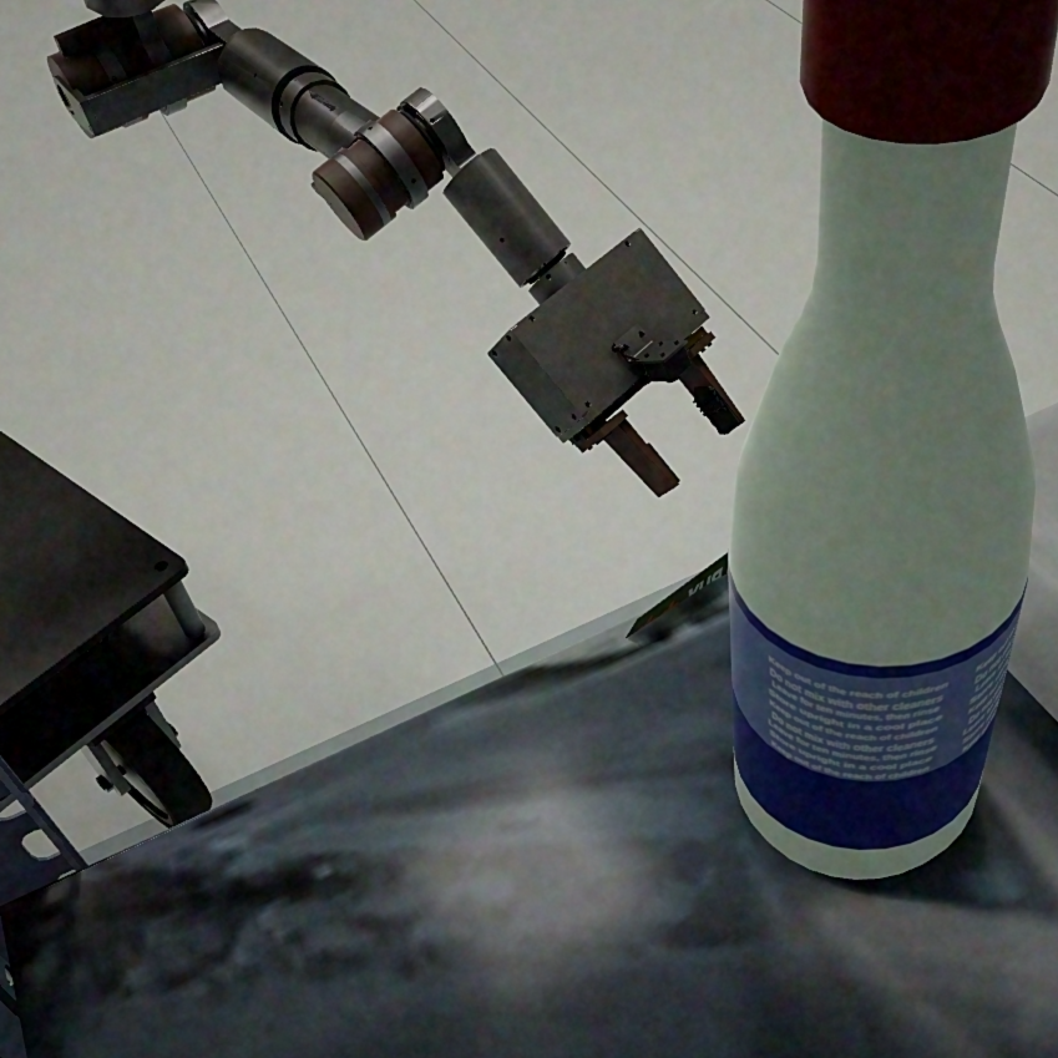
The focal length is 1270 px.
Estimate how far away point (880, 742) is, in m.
0.29
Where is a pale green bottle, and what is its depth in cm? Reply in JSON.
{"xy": [848, 698], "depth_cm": 28.2}
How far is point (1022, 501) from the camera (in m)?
0.26
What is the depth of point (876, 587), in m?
0.26
